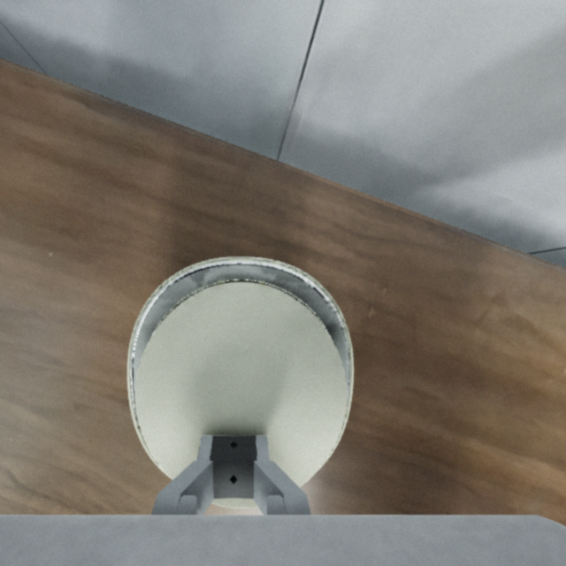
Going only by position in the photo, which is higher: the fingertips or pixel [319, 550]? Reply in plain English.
The fingertips are higher in the photo.
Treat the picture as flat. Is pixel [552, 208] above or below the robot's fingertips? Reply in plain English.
In the picture, pixel [552, 208] is above the robot's fingertips.
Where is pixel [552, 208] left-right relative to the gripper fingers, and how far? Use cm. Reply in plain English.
The left/right gap between the gripper fingers and pixel [552, 208] measures 35.6 centimeters right.
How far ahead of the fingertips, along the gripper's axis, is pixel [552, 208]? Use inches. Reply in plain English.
The along-axis distance from the fingertips to pixel [552, 208] works out to 9.6 inches.
